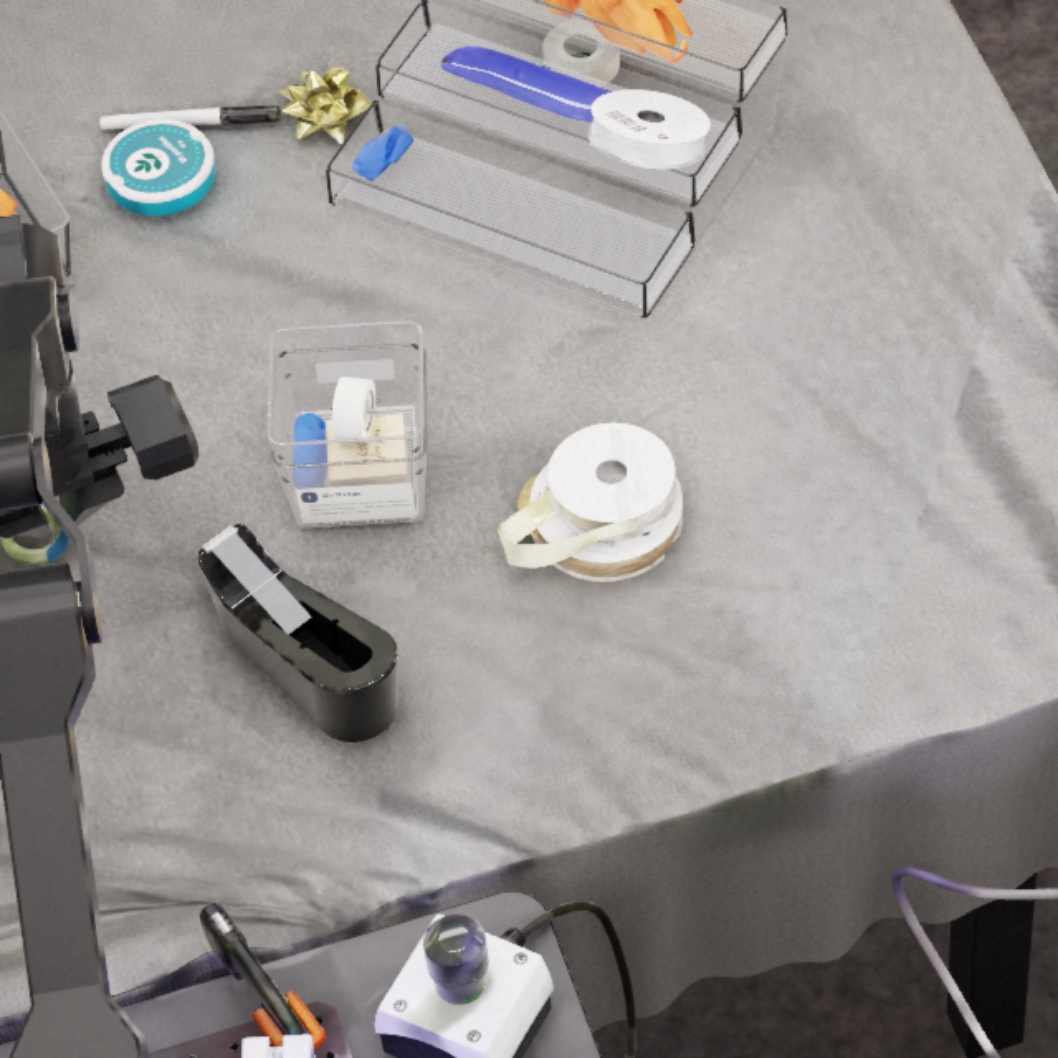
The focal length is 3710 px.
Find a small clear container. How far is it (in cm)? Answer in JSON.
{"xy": [366, 481], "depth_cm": 238.7}
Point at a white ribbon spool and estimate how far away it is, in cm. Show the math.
Location: (579, 475)
Edges: (516, 512), (674, 462)
Apparent span = sqrt((674 - 516)^2 + (512 - 462)^2) = 166 px
Physical span: about 10.8 cm
Distance = focal length * physical span / apparent span = 3710 * 10.8 / 166 = 241.4 cm
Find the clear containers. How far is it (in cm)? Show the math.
Location: (599, 235)
Edges: (388, 46), (743, 175)
Apparent span = sqrt((743 - 388)^2 + (175 - 46)^2) = 378 px
Physical span: about 27.0 cm
Distance = focal length * physical span / apparent span = 3710 * 27.0 / 378 = 265.0 cm
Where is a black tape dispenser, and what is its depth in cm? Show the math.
Location: (334, 671)
Edges: (211, 538), (393, 719)
Apparent span = sqrt((393 - 211)^2 + (719 - 538)^2) = 257 px
Physical span: about 16.4 cm
Distance = focal length * physical span / apparent span = 3710 * 16.4 / 257 = 236.7 cm
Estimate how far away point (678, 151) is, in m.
2.537
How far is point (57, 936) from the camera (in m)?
1.963
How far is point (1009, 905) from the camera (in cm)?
284.1
